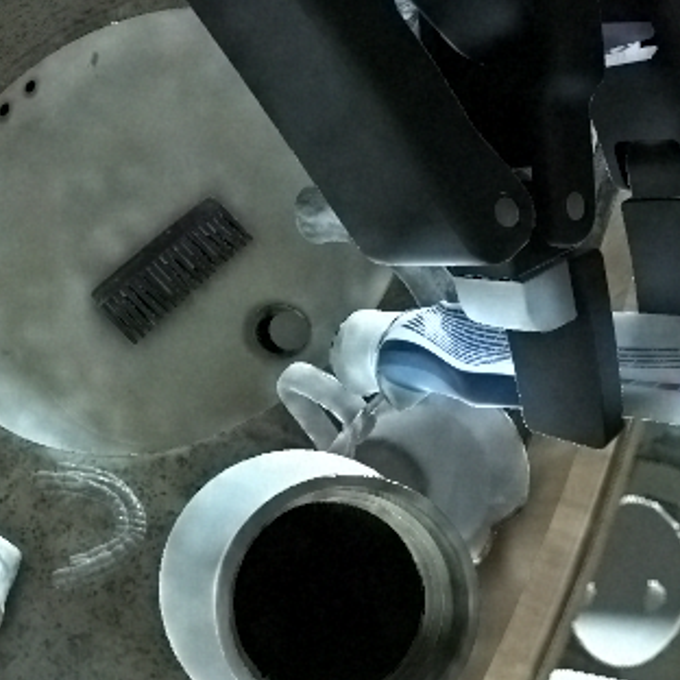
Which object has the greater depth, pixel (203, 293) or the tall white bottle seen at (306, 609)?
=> pixel (203, 293)
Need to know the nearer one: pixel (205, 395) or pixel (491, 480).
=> pixel (491, 480)
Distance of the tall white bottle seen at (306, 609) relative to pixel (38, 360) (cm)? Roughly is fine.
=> roughly 30 cm
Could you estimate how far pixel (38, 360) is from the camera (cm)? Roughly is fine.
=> roughly 44 cm
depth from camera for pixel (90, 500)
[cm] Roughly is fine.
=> roughly 32 cm
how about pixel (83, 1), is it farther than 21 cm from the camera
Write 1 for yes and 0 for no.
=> 1
